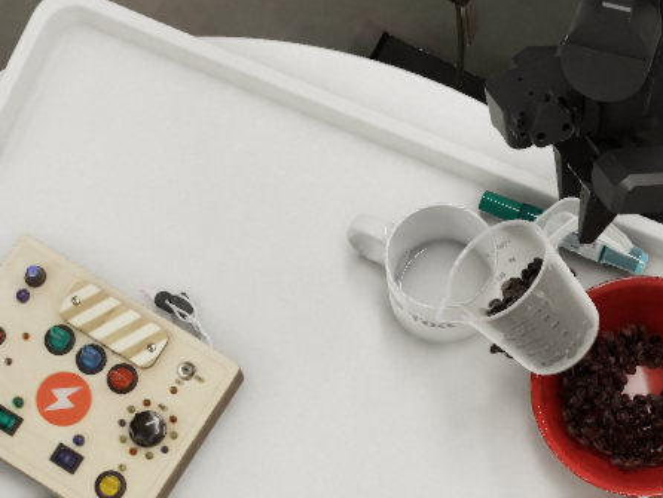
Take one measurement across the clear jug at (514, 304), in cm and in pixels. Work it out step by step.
Real size ≈ 10.3 cm
Edge pixels: (501, 223), (525, 367)
Size in pixels = √((525 - 501)² + (367 - 223)²) = 146 px
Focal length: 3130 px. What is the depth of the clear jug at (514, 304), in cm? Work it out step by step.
Distance = focal length × real size / size in pixels = 3130 × 10.3 / 146 = 220.8 cm
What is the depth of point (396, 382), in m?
2.322
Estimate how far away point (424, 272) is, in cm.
233.8
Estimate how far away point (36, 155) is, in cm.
237.5
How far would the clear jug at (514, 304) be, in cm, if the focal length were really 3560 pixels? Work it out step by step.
Distance = focal length × real size / size in pixels = 3560 × 10.3 / 146 = 251.2 cm
